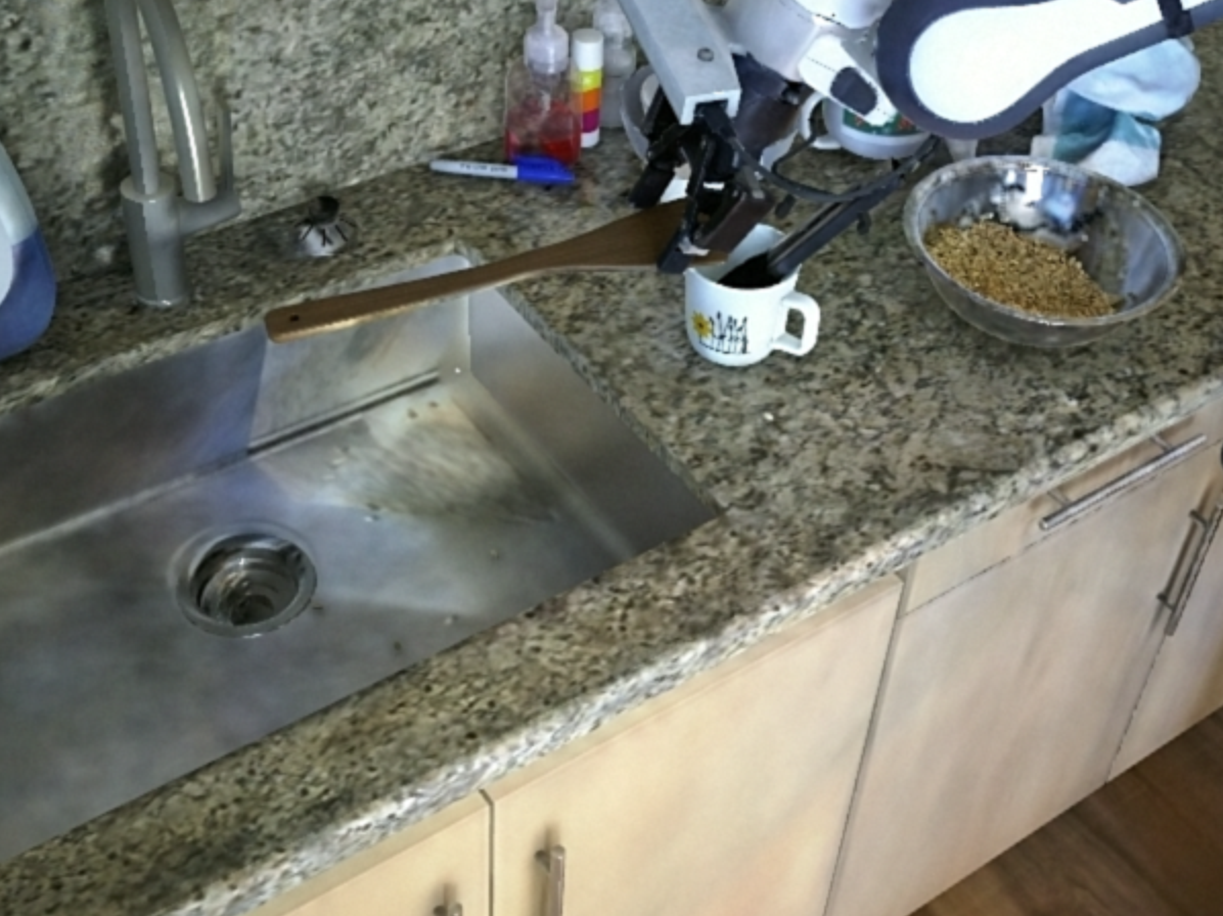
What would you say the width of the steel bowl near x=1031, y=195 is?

Approximately 0.24 m.

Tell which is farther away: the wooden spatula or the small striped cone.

The small striped cone.

